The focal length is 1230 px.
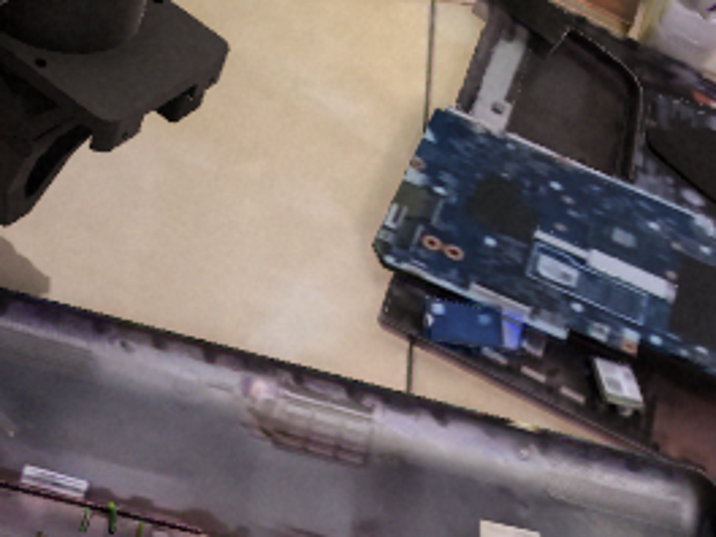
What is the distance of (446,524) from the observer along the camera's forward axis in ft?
1.558

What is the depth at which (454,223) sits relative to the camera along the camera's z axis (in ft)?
1.975

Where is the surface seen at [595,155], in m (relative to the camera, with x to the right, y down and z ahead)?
(0.130, -0.062, 0.696)

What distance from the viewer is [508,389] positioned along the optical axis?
55.0 centimetres

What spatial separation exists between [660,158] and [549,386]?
0.188 meters

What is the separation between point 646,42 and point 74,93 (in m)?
0.493

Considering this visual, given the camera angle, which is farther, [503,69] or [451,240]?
[503,69]

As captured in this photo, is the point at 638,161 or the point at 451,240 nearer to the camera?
the point at 451,240

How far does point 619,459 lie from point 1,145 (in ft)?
0.925

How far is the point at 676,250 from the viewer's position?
0.636 meters

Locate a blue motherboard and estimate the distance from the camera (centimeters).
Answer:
(459, 242), 59.4 centimeters

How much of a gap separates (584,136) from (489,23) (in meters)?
0.092

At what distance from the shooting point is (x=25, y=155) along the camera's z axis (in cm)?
38.6

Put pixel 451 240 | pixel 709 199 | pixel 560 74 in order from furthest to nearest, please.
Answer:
pixel 560 74 → pixel 709 199 → pixel 451 240

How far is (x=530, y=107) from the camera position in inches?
27.76

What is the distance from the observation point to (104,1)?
364 millimetres

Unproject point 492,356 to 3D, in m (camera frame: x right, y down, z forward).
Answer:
(0.060, 0.040, 0.560)

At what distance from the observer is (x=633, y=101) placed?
2.362 feet

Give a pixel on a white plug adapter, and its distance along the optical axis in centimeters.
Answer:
(714, 25), 77.7 centimeters
